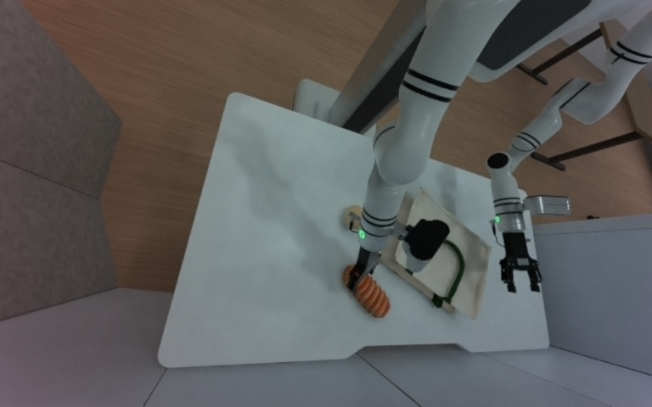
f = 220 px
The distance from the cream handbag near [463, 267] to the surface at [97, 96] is 1467 mm.
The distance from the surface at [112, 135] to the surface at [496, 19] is 1403 mm.
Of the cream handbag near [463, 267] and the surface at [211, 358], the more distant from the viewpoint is the cream handbag near [463, 267].
